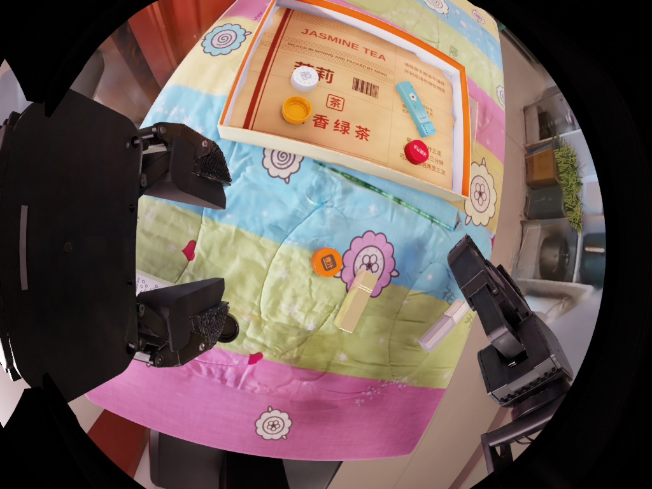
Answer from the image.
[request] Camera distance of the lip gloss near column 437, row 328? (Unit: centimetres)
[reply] 30.2cm.
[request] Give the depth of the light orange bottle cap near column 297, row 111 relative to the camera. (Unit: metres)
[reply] 0.253m.
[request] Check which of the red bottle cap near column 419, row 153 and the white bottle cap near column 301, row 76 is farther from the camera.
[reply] The red bottle cap.
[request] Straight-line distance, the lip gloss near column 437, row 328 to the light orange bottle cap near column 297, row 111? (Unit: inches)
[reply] 12.4in.
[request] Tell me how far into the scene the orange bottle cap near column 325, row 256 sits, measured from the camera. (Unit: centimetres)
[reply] 25.6cm.
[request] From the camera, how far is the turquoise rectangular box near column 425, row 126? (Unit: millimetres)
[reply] 289mm.
